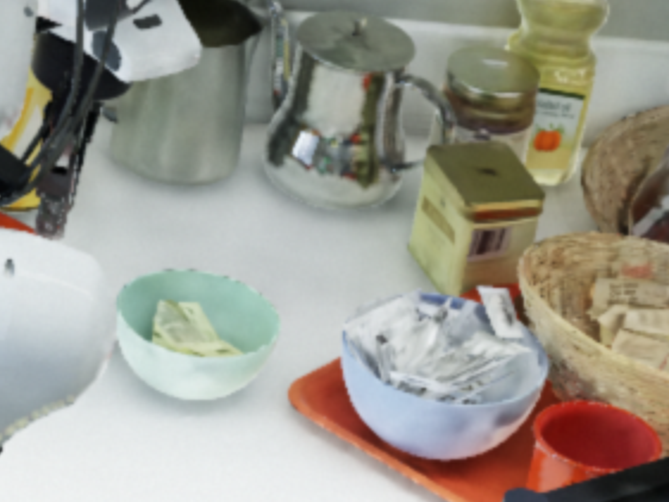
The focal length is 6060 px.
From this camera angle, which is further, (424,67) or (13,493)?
(424,67)

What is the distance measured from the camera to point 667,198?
15.050 feet

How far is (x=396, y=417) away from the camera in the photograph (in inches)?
168.55

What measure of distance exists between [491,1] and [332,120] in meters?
0.195

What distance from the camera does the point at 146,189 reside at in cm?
459.7

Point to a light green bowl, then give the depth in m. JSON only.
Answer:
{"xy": [239, 355], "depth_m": 4.310}

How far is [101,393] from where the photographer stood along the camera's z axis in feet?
14.244

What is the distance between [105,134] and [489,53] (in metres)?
0.301

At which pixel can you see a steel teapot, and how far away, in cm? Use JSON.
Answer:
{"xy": [346, 146], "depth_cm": 458.7}

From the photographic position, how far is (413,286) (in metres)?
4.538

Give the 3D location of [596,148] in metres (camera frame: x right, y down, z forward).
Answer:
(0.202, -0.079, 4.660)

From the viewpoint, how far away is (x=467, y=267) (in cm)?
451.1

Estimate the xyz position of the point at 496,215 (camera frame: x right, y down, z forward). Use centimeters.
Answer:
(12.0, -2.6, 449.3)

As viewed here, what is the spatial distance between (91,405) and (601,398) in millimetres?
364

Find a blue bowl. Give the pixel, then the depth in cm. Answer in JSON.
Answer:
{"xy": [451, 377], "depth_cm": 430.8}

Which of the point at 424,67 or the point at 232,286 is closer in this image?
the point at 232,286

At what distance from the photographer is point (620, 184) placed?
468.1 cm

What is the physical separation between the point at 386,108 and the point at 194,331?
0.314m

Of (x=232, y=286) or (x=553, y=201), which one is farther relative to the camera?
(x=553, y=201)

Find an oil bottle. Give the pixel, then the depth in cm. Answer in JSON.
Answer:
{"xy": [567, 65], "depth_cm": 464.5}

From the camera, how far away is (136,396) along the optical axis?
434.7 centimetres
